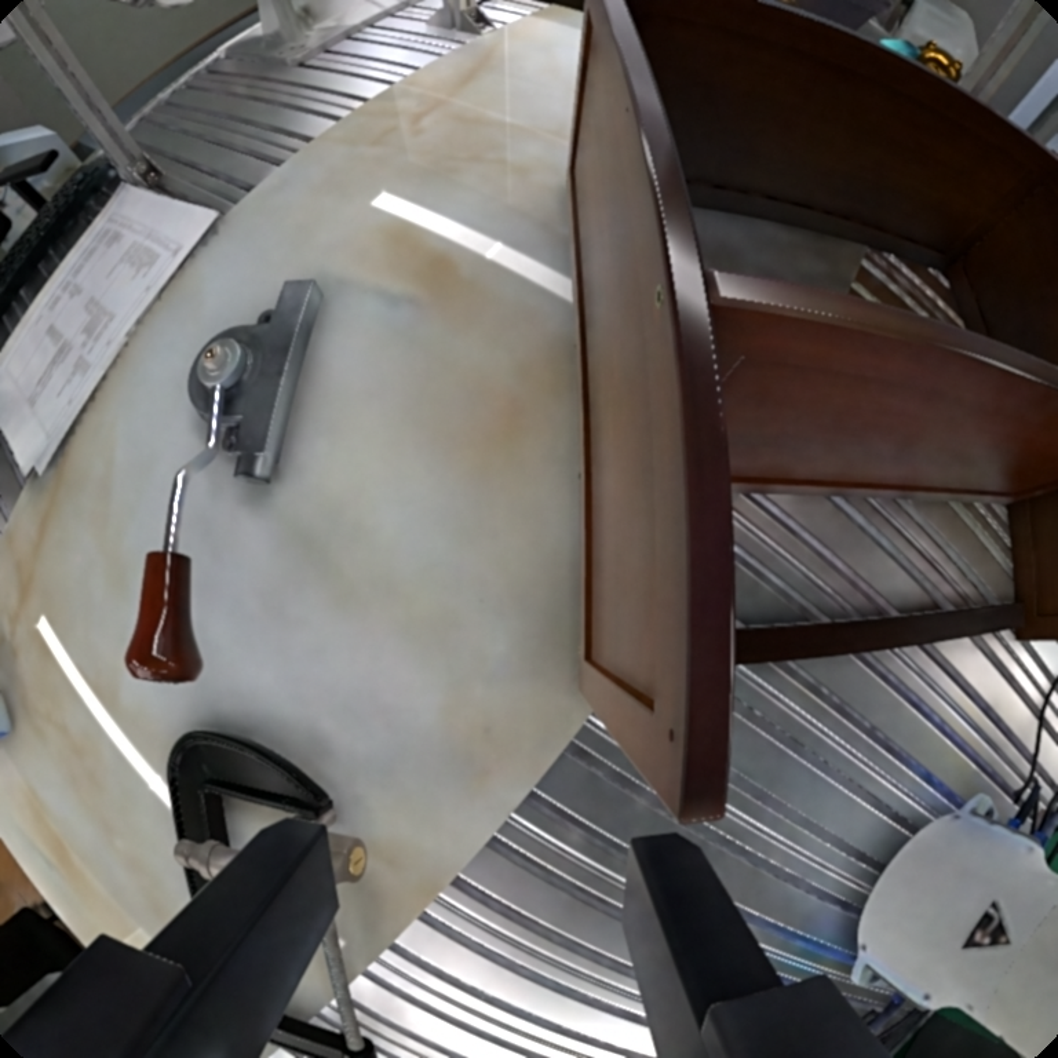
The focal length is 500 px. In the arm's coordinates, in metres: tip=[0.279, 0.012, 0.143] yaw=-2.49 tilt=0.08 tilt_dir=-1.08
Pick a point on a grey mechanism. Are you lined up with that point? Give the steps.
Grey mechanism: pixel (164, 648)
Going straight down, the gripper lands at: (512, 677)
Gap right in the image ≈ -0.176 m
Gap up in the image ≈ 0.015 m
Image right, in the arm's axes = (cos(yaw), sin(yaw)) = (cos(-2.49), sin(-2.49)) = (-0.795, -0.606)
Image up, in the arm's axes = (-sin(yaw), cos(yaw)) = (0.606, -0.795)
Move = gap right × image right + gap up × image up = -0.176 × (-0.795, -0.606) + 0.015 × (0.606, -0.795) = (0.149, 0.095) m
Target = tip + move = (0.279, 0.012) + (0.149, 0.095) = (0.428, 0.107) m
Distance to move = √(0.149² + 0.095²) = 0.177 m
Lined up (within 0.02 m)? 0.177 ≥ 0.02, so no
